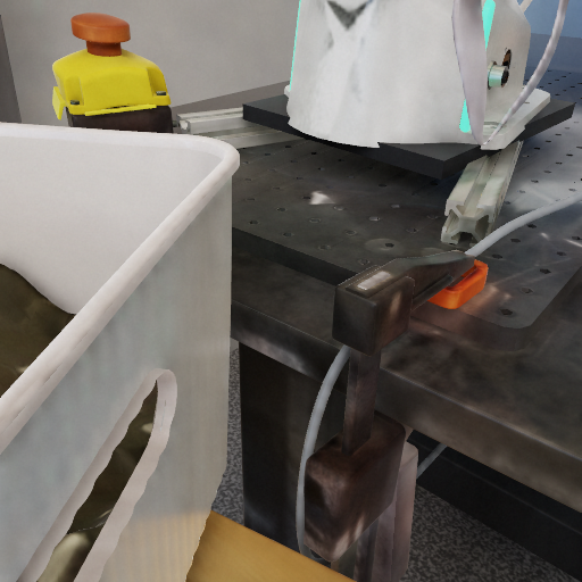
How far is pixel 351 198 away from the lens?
39.4cm

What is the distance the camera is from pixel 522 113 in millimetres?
433

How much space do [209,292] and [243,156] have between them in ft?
0.885

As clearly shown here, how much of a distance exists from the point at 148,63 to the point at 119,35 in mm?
28

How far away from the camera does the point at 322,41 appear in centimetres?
39.0

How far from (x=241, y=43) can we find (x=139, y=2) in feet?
0.786

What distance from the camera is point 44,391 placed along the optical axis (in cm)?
10.7

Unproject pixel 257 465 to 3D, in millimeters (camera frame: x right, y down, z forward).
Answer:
(-25, 132, 463)

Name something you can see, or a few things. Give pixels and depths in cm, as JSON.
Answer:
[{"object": "clamp", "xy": [341, 521], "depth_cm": 26.8}, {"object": "yellow emergency stop button", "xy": [115, 83], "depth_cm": 43.7}]

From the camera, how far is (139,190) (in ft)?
0.827

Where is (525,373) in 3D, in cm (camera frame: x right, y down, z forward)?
(9.9, 3.5, 26.0)

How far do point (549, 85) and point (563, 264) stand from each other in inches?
17.95

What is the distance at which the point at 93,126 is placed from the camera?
44.4 cm

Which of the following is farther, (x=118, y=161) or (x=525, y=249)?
(x=525, y=249)

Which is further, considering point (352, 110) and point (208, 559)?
point (352, 110)

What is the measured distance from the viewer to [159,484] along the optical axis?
0.189m

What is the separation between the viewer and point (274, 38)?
122.4 centimetres

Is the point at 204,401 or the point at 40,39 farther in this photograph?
the point at 40,39
